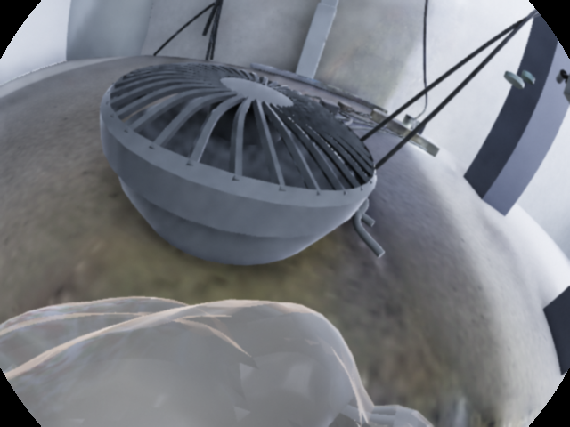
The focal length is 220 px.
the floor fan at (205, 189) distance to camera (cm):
7
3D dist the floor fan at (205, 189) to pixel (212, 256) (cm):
6
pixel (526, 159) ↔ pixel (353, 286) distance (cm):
68
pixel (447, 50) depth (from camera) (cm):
61
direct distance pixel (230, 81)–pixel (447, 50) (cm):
110
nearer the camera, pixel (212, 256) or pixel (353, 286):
pixel (212, 256)
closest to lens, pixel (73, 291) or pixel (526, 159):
pixel (73, 291)
